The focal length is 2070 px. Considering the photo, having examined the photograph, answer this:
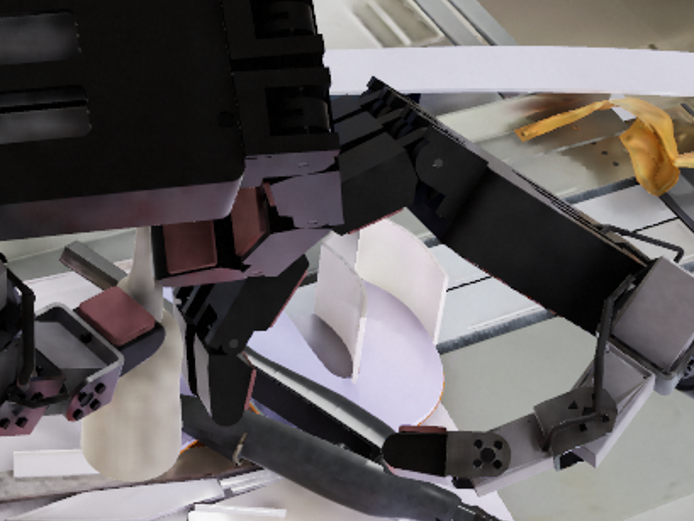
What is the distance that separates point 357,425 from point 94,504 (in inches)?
5.69

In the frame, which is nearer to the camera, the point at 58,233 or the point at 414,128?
the point at 58,233

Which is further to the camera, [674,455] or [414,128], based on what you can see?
[674,455]

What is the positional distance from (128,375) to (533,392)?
0.478 meters

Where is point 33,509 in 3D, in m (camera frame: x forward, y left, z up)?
(1.085, 0.164, -0.131)

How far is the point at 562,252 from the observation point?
0.886m

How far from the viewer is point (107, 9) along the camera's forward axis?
647mm

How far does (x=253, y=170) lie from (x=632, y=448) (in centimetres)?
57.0

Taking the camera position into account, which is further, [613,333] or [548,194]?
[548,194]

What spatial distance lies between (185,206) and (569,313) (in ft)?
0.940

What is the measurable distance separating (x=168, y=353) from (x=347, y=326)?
1.423 feet

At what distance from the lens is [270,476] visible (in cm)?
111.6

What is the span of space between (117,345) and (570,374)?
538 mm

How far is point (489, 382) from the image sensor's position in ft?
3.935

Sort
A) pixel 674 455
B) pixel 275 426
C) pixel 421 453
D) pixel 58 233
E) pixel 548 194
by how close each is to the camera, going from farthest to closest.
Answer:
1. pixel 674 455
2. pixel 275 426
3. pixel 548 194
4. pixel 421 453
5. pixel 58 233

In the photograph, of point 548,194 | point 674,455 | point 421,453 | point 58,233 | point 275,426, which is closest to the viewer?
point 58,233

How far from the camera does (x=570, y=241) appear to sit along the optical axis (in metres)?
0.885

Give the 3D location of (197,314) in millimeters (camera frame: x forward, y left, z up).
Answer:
(885, 64, -23)

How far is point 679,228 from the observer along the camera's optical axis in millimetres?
1321

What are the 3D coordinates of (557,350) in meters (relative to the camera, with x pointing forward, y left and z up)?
(1.225, -0.124, -0.053)

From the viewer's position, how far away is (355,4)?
1.563 metres

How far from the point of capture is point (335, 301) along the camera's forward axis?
1.195m

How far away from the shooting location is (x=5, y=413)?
0.661 meters
